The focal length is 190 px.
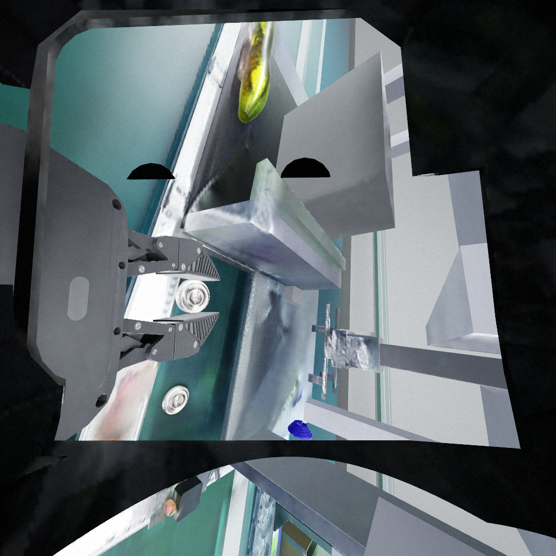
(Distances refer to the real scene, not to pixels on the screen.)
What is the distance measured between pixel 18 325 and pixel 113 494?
22mm

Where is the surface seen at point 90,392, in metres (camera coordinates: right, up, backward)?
(-0.059, -0.036, -0.059)

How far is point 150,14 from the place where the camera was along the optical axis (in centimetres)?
2.3

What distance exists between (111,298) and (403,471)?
86mm

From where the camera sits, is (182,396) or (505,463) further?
(182,396)

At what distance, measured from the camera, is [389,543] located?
0.423 ft

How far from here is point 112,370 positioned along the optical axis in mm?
67

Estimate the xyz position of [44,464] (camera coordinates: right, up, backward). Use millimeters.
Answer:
(-12, -10, -10)

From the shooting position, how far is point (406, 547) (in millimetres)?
128

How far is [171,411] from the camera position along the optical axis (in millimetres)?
264

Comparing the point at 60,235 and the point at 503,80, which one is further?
the point at 60,235

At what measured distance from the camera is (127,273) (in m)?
0.089

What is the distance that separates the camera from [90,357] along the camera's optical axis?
0.194ft

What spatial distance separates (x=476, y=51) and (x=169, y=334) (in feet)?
0.476

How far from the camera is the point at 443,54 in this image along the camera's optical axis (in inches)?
0.68

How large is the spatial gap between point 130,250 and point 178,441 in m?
0.113
